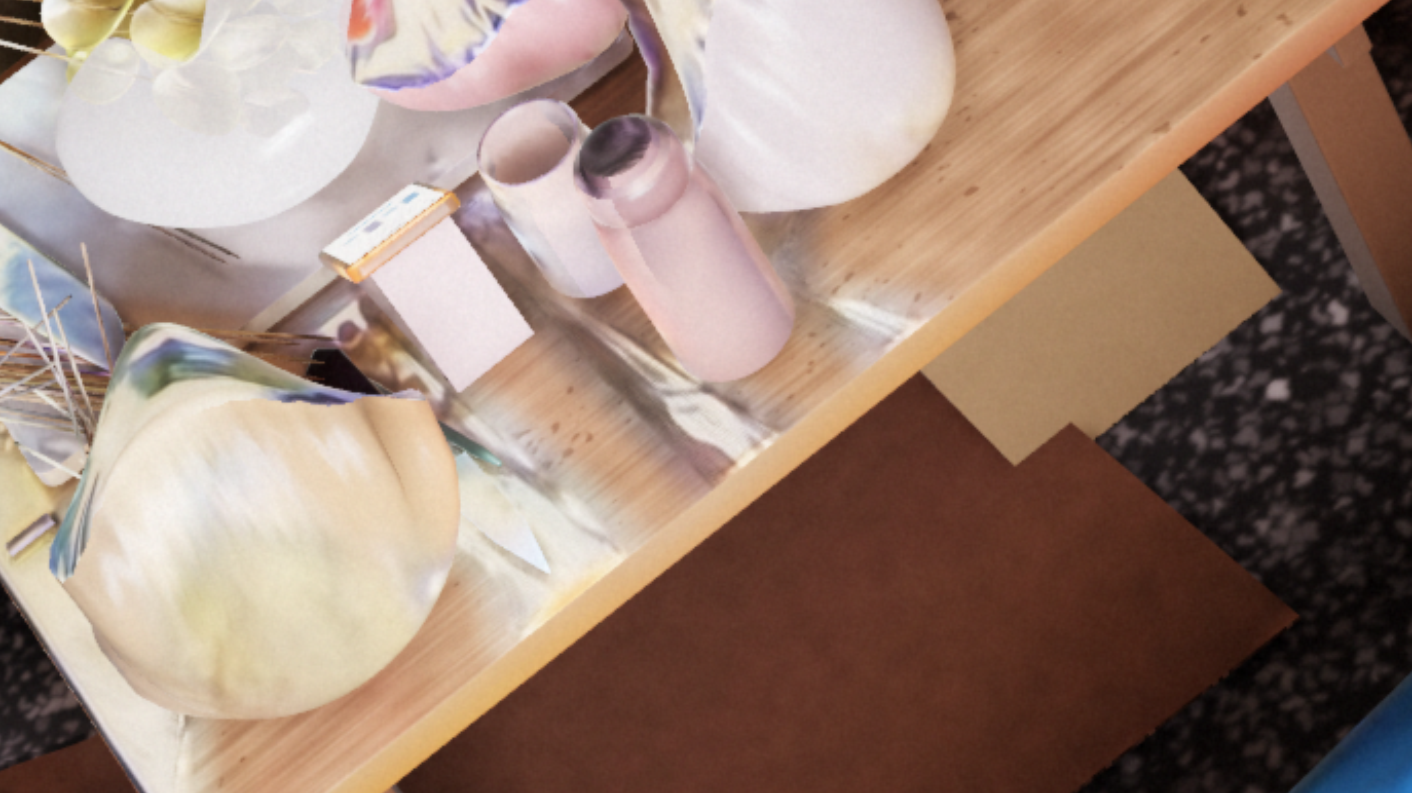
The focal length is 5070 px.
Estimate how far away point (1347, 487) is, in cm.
317.8
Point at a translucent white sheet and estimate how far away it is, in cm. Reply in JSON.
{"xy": [268, 33], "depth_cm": 305.6}
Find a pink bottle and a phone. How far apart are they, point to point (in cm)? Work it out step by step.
Pink bottle: at (629, 159), depth ≈ 275.0 cm
Phone: at (358, 243), depth ≈ 292.9 cm
Offset in the image plane ≈ 16.4 cm
Depth offset = 292.9 − 275.0 = 17.9 cm
Distance = √(offset in the image plane² + depth offset²) = √(16.4² + 17.9²) = 24.3 cm
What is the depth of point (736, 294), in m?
2.818
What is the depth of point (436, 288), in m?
2.899
